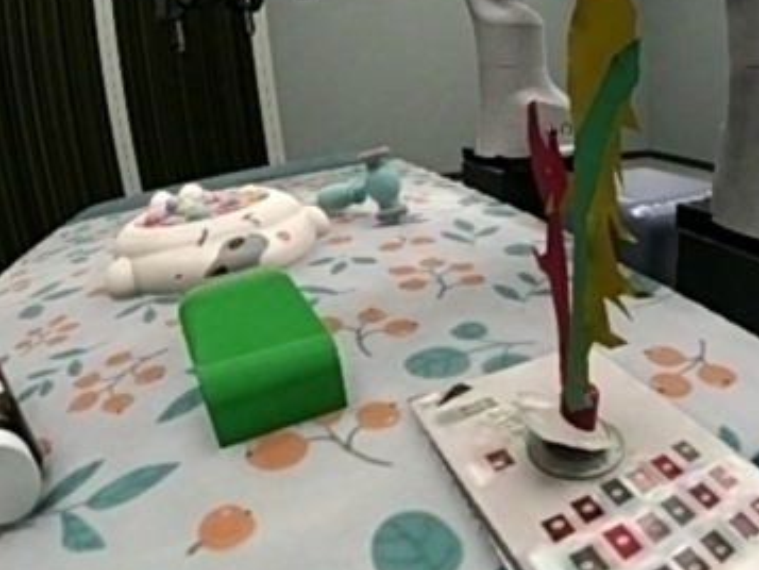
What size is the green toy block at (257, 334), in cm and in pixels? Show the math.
Actual size ≈ 7.8 cm
Endpoints: (238, 276), (288, 427)
Size in pixels = √((288 - 238)² + (427 - 276)²) = 159 px
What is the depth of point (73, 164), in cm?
122.4
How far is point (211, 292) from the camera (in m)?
0.251
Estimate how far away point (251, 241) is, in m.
0.445
